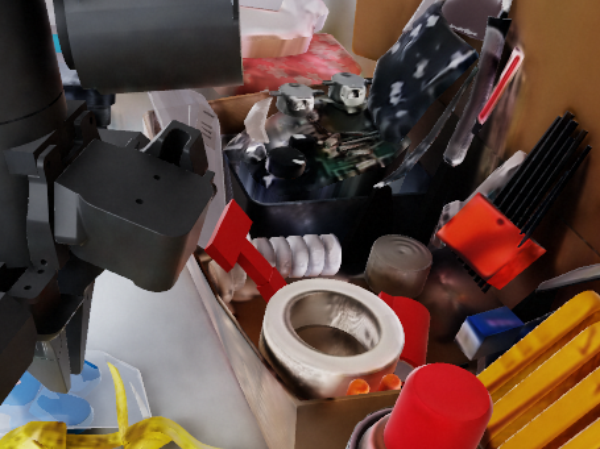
Depth to point [583, 123], please. (in inches) Just the number.
20.2
Depth-wise, which is further back, point [274, 356] or point [483, 353]?
point [483, 353]
What is the depth value of point [522, 441] in inches? Just the number.
13.7
How far does point [329, 83] sit from point [522, 441] in inches? Just the number.
13.1
Give me the range from the camera to point [390, 225]. (in inches) Just the number.
23.4
Quick one: depth of point [306, 245] in inches? Just the number.
22.1
From the camera, how far is point [329, 83] in inches? Just the number.
24.0
